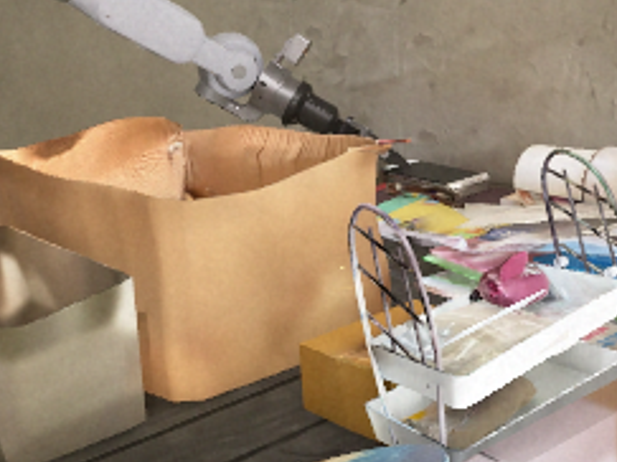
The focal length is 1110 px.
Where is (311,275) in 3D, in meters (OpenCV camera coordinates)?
(0.002, 0.041, 1.026)

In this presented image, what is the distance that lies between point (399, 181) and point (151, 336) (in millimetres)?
661

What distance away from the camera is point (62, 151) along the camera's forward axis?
49.30 inches

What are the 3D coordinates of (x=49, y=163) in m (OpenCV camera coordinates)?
(-0.288, -0.075, 1.243)

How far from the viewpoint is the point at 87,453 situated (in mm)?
909

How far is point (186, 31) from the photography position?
1506 millimetres

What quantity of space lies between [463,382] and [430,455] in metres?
0.05

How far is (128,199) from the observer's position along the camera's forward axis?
3.085ft

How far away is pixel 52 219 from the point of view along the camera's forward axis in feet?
3.43

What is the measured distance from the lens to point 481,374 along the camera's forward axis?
73.8 centimetres

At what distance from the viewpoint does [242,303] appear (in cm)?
97.7

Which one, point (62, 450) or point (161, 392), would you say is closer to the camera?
point (62, 450)

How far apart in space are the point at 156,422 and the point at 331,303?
0.664ft

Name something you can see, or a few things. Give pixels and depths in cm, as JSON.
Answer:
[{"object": "grey bin", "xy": [59, 351], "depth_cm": 87.7}]

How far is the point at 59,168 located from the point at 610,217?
612mm

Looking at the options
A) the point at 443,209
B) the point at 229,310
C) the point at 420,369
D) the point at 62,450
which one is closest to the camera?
the point at 420,369

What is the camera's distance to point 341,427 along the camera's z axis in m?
0.92

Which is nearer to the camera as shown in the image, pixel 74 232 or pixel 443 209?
pixel 74 232
